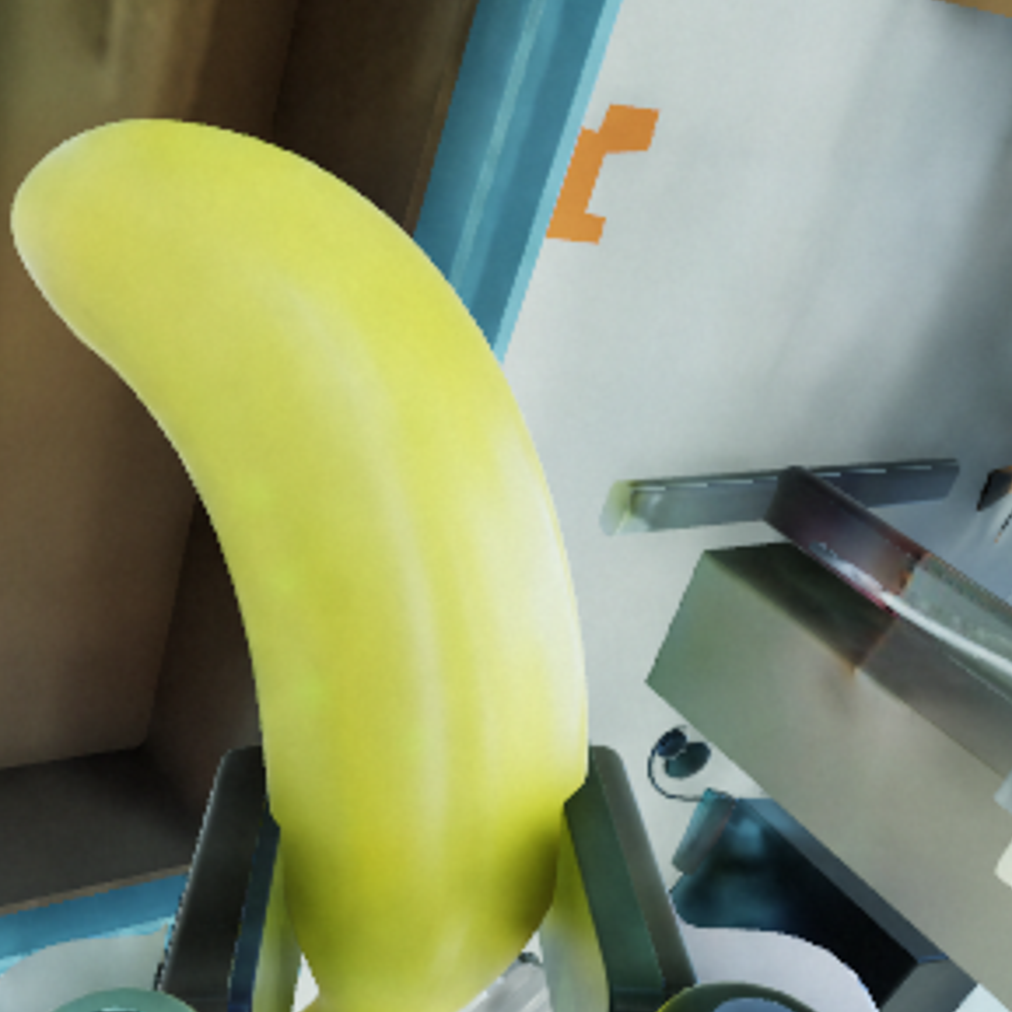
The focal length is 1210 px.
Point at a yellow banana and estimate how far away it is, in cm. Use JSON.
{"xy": [323, 491], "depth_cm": 9.0}
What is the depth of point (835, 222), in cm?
138.9
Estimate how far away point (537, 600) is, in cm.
9.7
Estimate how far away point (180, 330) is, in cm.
9.3
